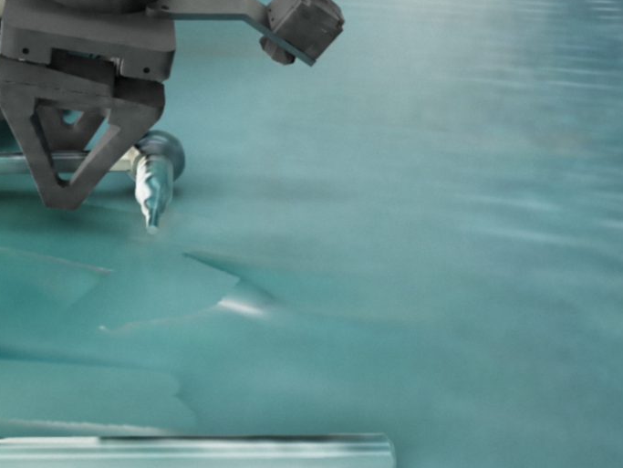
Estimate the camera's range to the point at (181,303). Reply in plain English. -> Close to 14.8 inches.
Tell me which of the point at (47,375) and the point at (462,12) sits nearer to the lens. Reply in plain English. -> That would be the point at (47,375).
Any idea how far the point at (196,403) is from the point at (138,329)? Reply in plain English. -> It comes to 2.0 inches.
Tell me which of the point at (330,176) and the point at (138,329) is more distant from the lens. Reply in plain English. -> That's the point at (330,176).
What's the distance from my viewpoint to the point at (196,403)? Reply in plain English. -> Looks like 12.5 inches.
Under 31 inches from the camera, the point at (171,366)? Answer yes or no. -> yes
